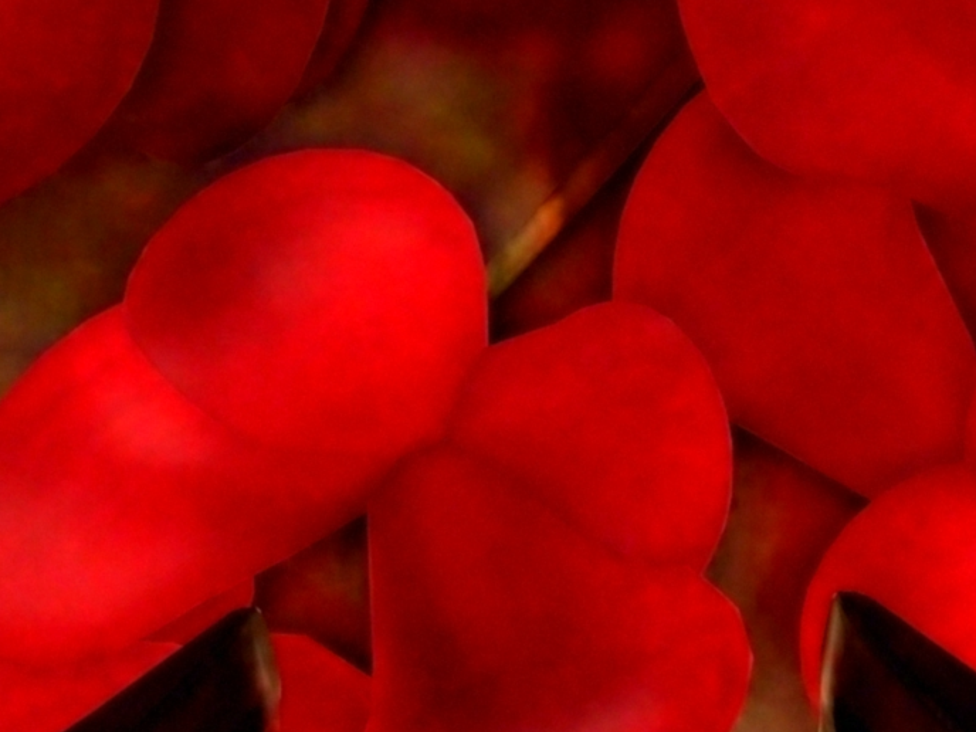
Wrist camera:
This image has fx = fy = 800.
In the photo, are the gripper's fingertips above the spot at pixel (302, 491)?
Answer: No.
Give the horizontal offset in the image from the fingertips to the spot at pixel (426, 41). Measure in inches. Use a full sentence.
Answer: The lateral offset of the spot at pixel (426, 41) from the gripper fingertips is 0.7 in to the left.
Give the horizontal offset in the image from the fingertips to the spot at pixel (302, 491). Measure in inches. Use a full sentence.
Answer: The lateral offset of the spot at pixel (302, 491) from the gripper fingertips is 1.4 in to the left.
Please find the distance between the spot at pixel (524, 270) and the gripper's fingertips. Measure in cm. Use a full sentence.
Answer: The spot at pixel (524, 270) lies roughly 6.5 cm from the fingertips.
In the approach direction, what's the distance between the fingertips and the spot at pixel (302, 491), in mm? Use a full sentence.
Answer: The gripper's remaining advance to be level with the spot at pixel (302, 491) is 24 mm.
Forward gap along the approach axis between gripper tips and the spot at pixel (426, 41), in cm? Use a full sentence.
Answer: The spot at pixel (426, 41) lies ahead of the gripper tips, along the gripper axis, by 7.2 cm.
